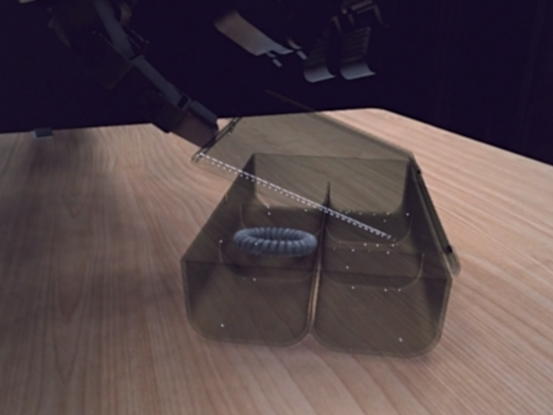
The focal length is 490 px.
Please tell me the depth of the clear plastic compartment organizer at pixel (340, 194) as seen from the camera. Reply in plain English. Its depth is about 22.4 centimetres.
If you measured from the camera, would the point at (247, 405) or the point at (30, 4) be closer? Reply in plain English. It's the point at (247, 405).
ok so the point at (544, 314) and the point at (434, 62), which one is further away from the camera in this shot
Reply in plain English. My answer is the point at (434, 62).
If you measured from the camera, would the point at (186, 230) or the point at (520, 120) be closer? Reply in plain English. The point at (186, 230), by the look of it.
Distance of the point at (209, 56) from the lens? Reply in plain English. Depth: 164.0 centimetres.
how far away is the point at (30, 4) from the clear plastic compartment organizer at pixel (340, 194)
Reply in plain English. approx 155.1 centimetres
